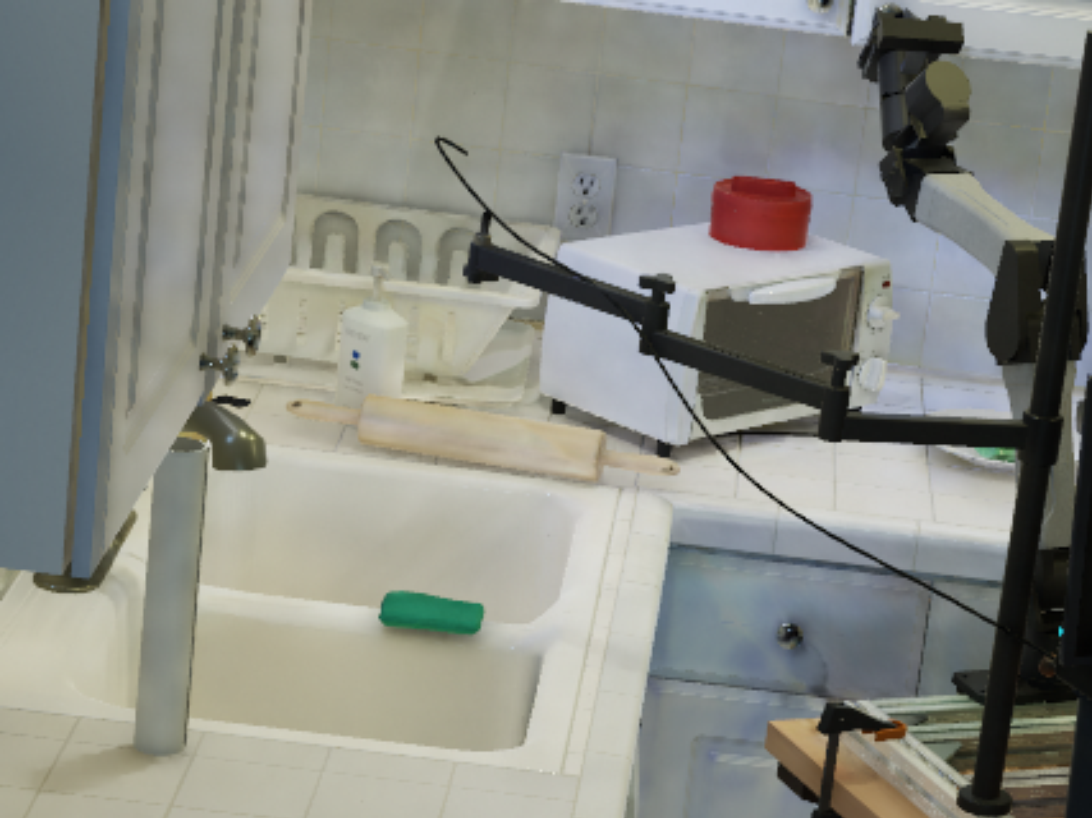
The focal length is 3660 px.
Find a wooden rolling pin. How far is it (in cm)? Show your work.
Pixel: (474, 443)
Edges: (286, 405), (679, 469)
Size in the image = √((679 - 286)² + (469 - 405)²) = 398 px
Actual size ≈ 44.8 cm
Depth = focal length × actual size / size in the image = 3660 × 44.8 / 398 = 412.0 cm
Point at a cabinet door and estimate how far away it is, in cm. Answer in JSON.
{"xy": [167, 313], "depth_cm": 236.6}
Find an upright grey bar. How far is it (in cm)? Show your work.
Pixel: (170, 732)
Edges: (158, 756), (183, 437)
Size in the image = √((183 - 158)² + (756 - 437)²) = 320 px
Actual size ≈ 28.1 cm
Depth = focal length × actual size / size in the image = 3660 × 28.1 / 320 = 321.4 cm
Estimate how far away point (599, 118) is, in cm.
454.9
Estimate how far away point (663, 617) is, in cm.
408.4
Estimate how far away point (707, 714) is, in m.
4.117
